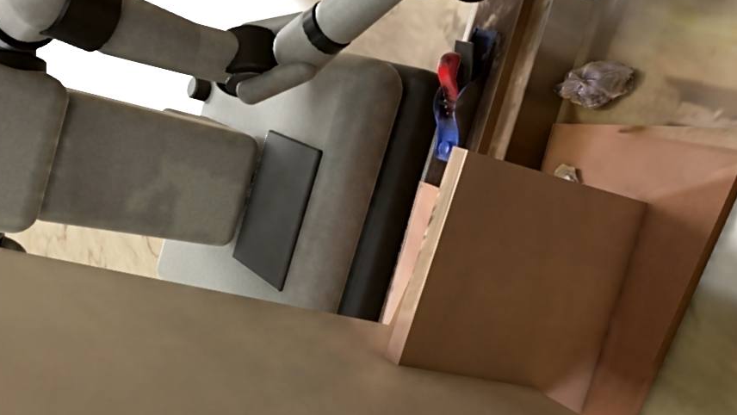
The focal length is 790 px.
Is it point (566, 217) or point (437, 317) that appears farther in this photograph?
point (566, 217)

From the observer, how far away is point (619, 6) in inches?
37.25

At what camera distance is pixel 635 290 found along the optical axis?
2.781 ft

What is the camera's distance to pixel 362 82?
102.4 cm

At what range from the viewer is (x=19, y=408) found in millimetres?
349

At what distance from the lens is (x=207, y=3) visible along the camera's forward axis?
189.7 centimetres

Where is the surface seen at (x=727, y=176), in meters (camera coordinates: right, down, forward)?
(0.361, -0.031, 0.786)

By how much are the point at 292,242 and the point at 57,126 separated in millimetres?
325

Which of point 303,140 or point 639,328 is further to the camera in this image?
point 303,140

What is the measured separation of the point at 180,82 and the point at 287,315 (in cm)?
133.9

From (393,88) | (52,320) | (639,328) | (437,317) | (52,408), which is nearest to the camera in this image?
(52,408)

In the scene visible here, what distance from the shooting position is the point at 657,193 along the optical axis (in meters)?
0.845

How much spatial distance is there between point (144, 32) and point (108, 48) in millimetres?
45

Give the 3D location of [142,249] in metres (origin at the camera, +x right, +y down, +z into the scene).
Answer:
(-0.552, 0.102, 1.953)

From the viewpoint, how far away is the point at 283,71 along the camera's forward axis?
3.223 feet

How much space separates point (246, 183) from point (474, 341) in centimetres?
51.0

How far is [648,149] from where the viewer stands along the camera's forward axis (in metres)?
0.862
